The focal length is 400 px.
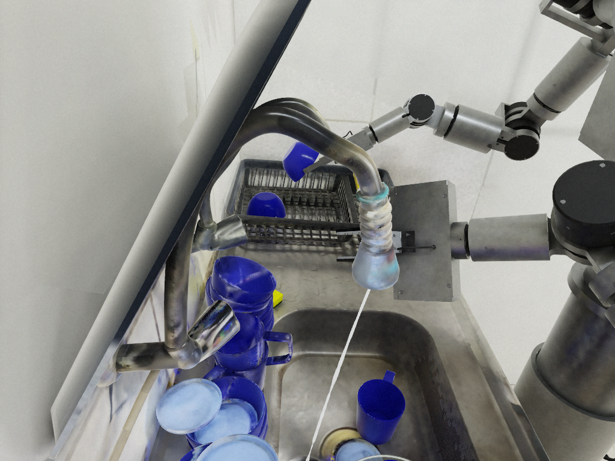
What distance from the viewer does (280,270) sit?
910mm

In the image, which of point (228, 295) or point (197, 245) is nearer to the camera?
point (197, 245)

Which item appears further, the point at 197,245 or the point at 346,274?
the point at 346,274

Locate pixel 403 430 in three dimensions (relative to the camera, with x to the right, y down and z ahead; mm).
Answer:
(173, 359, 712)

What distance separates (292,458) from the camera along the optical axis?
25.89 inches

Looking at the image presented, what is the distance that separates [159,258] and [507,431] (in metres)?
0.630

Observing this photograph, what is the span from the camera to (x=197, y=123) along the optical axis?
0.173 meters

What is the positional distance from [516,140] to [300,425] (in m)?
0.765

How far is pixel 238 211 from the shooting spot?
1.033 m

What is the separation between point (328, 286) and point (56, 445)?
2.169 feet

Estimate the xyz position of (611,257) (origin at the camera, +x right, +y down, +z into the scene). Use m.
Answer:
(0.275, 0.025, 0.358)

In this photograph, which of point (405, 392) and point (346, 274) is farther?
point (346, 274)

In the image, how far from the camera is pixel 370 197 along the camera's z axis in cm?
33.8

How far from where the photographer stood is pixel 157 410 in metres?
0.500

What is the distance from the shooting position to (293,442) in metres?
0.681

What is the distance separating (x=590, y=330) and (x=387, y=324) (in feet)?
1.175

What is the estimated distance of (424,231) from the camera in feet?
1.598
